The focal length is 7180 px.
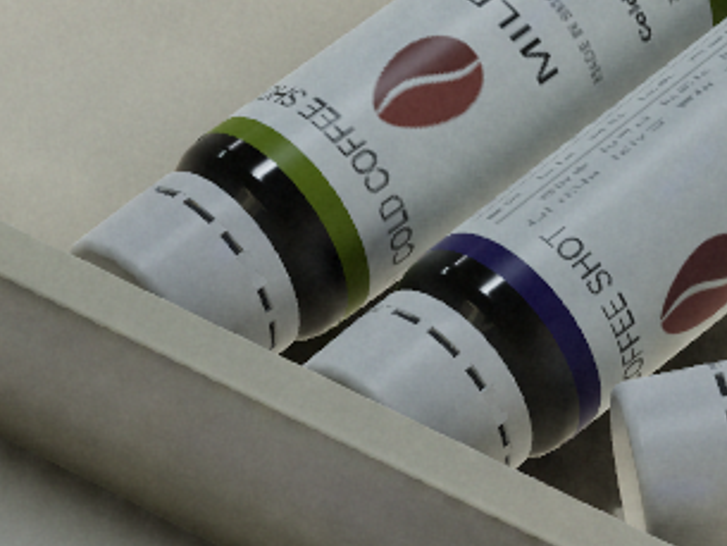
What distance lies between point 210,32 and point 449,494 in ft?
0.323

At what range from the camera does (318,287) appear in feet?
2.374

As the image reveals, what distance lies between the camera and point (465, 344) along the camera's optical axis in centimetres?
70.6

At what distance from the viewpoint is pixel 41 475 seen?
0.731m

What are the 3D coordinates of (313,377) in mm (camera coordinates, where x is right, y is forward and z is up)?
(-5, 700, -10)

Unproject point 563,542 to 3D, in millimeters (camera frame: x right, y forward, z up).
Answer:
(19, 683, -26)

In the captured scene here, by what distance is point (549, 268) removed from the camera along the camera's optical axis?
0.711 metres

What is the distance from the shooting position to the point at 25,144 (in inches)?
30.00

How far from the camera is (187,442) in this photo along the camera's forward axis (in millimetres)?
712

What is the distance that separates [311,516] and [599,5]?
6.7 cm

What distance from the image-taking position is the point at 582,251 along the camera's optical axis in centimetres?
71.2

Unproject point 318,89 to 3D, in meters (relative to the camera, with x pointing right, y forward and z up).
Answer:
(-0.005, 0.729, 0.019)

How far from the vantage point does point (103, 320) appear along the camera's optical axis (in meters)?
0.708

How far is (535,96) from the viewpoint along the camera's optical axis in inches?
28.93
